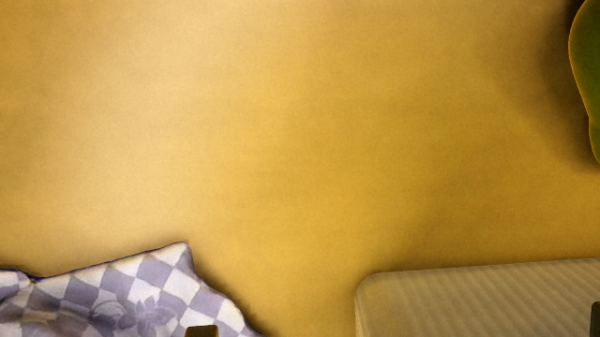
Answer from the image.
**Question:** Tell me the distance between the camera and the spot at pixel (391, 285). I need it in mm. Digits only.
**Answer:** 333

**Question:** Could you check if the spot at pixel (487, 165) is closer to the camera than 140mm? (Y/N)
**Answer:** N.

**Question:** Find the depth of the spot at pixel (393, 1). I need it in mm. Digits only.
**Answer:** 326

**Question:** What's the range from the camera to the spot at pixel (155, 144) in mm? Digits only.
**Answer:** 336

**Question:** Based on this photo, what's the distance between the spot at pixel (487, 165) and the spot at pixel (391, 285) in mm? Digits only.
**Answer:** 81

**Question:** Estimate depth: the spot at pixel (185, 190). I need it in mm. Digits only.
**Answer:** 341

